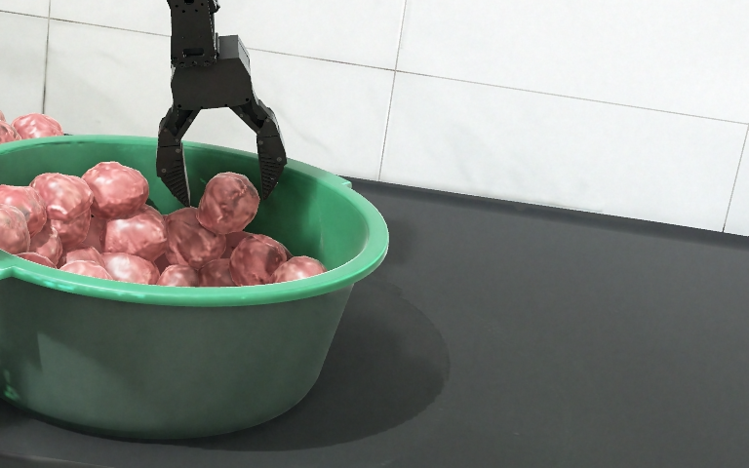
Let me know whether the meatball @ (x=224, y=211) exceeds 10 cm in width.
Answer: No
